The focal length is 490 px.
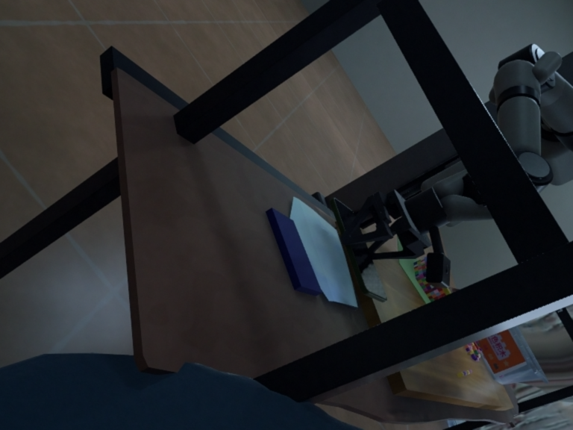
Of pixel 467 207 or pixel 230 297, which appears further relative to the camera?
pixel 467 207

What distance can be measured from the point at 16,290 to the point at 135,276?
0.527 meters

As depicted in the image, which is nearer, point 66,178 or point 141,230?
point 141,230

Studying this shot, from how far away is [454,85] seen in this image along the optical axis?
38.7 cm

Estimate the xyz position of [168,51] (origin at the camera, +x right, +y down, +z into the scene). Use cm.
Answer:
(-42.9, -59.8, 179.5)

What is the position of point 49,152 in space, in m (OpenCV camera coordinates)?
(-0.488, -0.128, 1.012)

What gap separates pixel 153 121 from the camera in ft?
1.708

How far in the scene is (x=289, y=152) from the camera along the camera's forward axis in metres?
2.431

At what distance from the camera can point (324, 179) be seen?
2.737 m

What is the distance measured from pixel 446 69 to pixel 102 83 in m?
0.346

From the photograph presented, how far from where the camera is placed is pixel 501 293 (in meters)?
0.306

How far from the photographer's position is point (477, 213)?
68.3cm

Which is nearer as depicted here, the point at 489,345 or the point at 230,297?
the point at 230,297

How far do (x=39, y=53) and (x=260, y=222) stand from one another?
85.1 cm

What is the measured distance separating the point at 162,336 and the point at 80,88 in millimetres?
1025

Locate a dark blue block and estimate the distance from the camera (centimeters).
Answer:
[295,269], 61.1 centimeters

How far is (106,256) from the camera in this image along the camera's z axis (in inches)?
39.37

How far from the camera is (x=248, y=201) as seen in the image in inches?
24.52
